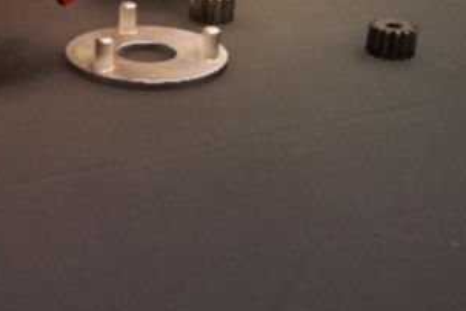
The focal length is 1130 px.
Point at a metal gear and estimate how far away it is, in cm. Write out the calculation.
Position in the image: (386, 36)
Opposite edges: (367, 35), (416, 43)
Size in pixels = √((416 − 367)² + (43 − 35)²) = 50 px
Real size ≈ 4.2 cm
Depth = focal length × real size ÷ size in pixels = 1130 × 4.2 ÷ 50 = 94.9 cm
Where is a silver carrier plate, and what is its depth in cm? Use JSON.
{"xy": [189, 59], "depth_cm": 94.1}
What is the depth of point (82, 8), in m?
1.08
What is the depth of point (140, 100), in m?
0.88
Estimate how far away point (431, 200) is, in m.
0.74
